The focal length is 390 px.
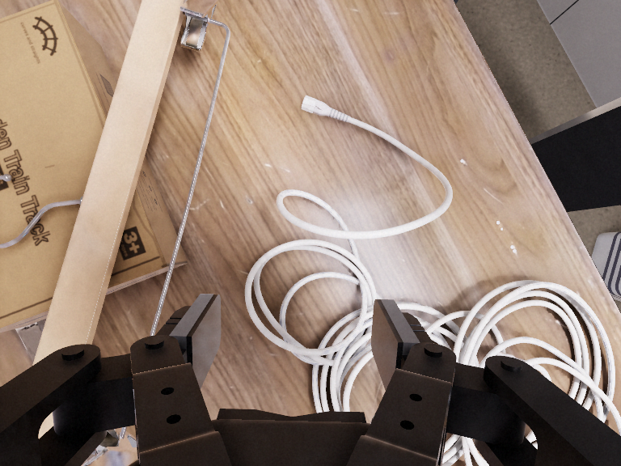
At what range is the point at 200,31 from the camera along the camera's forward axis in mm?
290

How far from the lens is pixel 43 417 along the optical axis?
8.2 centimetres

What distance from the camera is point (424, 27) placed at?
1.186 ft

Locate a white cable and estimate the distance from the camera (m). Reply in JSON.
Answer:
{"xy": [316, 359], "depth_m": 0.311}

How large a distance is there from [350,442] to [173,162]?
316 millimetres

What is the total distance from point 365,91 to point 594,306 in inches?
11.31

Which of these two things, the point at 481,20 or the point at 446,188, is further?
the point at 481,20

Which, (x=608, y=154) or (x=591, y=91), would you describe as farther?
(x=591, y=91)

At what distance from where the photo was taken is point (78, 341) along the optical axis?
0.25 meters

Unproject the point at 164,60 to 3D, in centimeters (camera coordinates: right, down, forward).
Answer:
(-10.3, -12.2, 27.7)

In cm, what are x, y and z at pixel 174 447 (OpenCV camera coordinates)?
(-2.1, 3.3, 6.0)

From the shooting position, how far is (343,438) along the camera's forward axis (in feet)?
0.25

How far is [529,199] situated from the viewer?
14.19 inches

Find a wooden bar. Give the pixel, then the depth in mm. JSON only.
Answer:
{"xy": [147, 84], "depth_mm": 272}

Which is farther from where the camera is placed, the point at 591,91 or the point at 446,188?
the point at 591,91

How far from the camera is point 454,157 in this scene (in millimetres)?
358

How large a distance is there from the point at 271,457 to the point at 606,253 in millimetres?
1461

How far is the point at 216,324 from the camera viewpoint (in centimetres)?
14.4

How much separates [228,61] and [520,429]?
1.137 feet
